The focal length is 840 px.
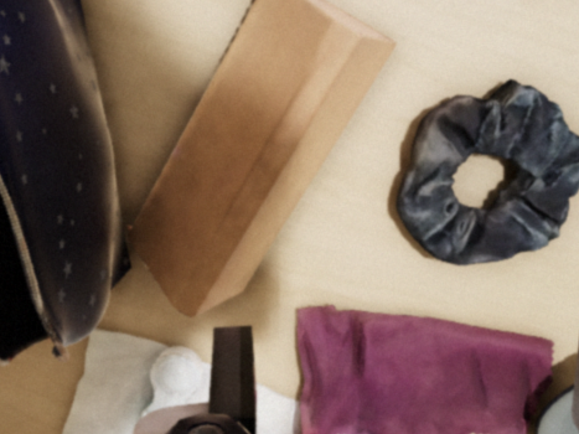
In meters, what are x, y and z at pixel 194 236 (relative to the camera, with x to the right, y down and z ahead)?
(-0.047, 0.010, 0.417)

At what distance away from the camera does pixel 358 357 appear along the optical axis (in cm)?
48.3

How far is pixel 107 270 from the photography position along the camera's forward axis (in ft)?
1.407

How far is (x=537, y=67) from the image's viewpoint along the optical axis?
43.1 centimetres

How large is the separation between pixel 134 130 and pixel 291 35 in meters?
0.113

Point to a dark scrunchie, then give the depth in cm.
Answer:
[443, 220], 43.6 cm

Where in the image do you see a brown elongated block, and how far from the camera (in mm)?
(285, 94), 386 mm

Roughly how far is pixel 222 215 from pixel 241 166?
0.025 m

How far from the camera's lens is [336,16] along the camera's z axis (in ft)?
1.275

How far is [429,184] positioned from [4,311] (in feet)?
0.749

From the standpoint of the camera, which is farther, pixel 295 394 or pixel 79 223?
pixel 295 394

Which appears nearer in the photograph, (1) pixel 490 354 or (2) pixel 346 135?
(2) pixel 346 135

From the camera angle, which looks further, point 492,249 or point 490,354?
point 490,354

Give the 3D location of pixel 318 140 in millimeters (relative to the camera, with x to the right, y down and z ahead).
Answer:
(14, -37, 413)

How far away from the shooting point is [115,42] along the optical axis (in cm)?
43.9

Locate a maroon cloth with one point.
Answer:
[362,385]

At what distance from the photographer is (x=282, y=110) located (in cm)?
38.6

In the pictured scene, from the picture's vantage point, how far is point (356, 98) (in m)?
0.424

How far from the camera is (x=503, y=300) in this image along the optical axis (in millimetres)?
473

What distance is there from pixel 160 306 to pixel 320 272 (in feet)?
0.315
